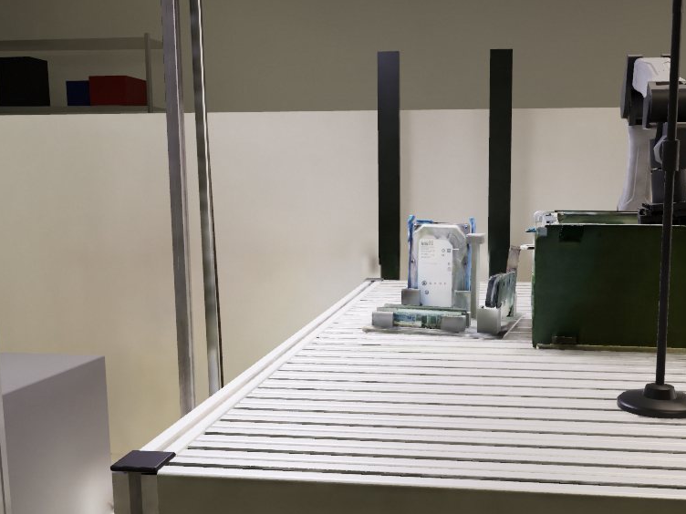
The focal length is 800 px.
Who's closer to the camera, the point at (x=507, y=200) or the grey parts holder at (x=475, y=316)? The grey parts holder at (x=475, y=316)
For this image, determine the depth of the ram stick at (x=416, y=314). Report lengths in centimetres. No need to be exact. Write numbers in words. One hundred twenty centimetres
Measure the point at (x=150, y=279) to the grey parts holder at (x=475, y=316), straight line. Report lengths in centimetres. No need to be exact. Write numbers in words. One hundred fifty-eight centimetres
How distant is the graphics card at (x=504, y=282) from the ram stick at (x=416, y=314)? Report lengths in centimetres. No need to be exact. Write numbers in words. Fourteen centimetres
Tell me how far into the scene the graphics card at (x=504, y=282) sits, measured from the camera. Report lengths in centimetres. No need to be exact. Write numbers in words. One hundred eighteen centimetres
Range to the point at (x=644, y=200)? Report lengths in centimetres. No need to be exact. Write numbers in words. One hundred fifty-five centimetres
